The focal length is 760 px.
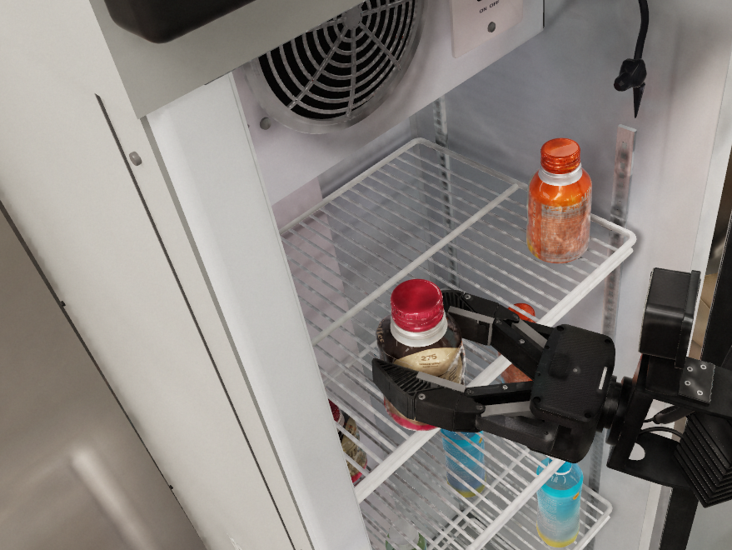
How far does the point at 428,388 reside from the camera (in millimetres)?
542

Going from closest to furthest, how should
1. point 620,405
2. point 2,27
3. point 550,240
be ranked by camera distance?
1. point 2,27
2. point 620,405
3. point 550,240

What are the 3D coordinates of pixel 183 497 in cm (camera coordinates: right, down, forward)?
(-25.0, 30.6, 104.7)

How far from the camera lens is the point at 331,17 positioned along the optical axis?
13.41 inches

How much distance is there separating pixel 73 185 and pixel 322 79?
23.0 centimetres

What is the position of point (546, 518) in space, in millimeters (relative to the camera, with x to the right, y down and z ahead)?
(266, 358, 1117)

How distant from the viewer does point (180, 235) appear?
354mm

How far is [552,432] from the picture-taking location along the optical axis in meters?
0.518

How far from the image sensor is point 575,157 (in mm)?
735

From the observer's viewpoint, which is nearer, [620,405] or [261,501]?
[620,405]

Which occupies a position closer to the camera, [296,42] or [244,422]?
[244,422]

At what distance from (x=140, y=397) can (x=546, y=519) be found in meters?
0.641

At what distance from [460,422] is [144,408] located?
0.418 meters

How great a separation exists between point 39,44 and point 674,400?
41.4cm

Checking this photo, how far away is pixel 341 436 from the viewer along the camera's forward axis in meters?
0.913

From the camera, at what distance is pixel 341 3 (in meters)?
0.341

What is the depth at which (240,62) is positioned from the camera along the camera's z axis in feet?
1.043

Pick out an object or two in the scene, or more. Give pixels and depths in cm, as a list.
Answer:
- orange capped bottle [553, 217]: 76.7 cm
